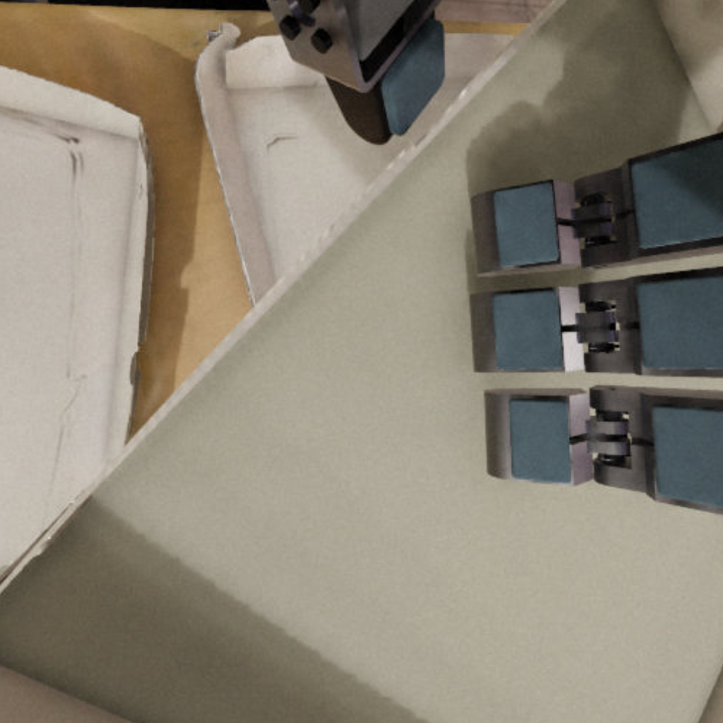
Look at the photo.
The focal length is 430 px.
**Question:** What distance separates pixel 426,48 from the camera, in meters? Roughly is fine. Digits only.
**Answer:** 0.09

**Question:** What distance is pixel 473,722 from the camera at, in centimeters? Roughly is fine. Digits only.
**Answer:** 19

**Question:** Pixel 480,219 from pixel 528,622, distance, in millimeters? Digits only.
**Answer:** 169

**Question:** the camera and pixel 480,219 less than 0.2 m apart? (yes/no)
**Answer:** yes

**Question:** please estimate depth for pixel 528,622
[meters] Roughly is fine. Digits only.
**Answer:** 0.19

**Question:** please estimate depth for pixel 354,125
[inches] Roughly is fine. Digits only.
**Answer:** 4

